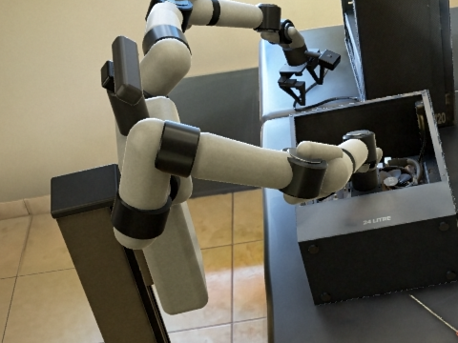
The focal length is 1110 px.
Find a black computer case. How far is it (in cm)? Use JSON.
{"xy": [416, 217], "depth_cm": 218.0}
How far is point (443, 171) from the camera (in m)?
2.274
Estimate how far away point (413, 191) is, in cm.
224.1
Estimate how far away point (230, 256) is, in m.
3.732
